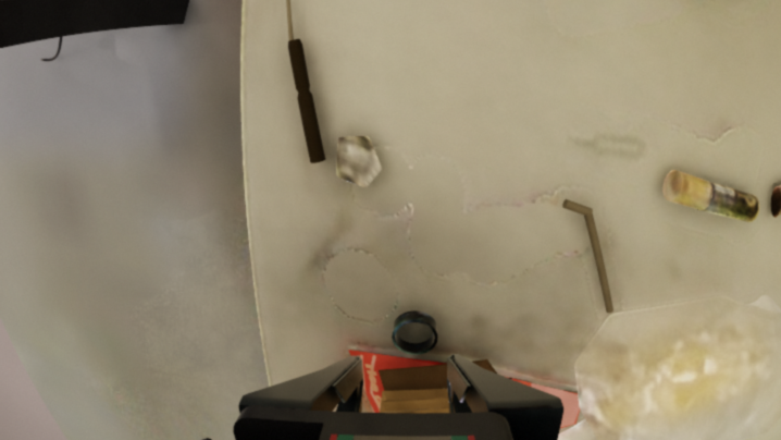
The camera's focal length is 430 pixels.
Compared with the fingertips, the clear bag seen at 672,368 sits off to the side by 5.5 in to the right.
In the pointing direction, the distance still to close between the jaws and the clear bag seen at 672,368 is 0.5 in.
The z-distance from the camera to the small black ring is 7.8 in.
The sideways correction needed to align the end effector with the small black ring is 0.2 in to the right.
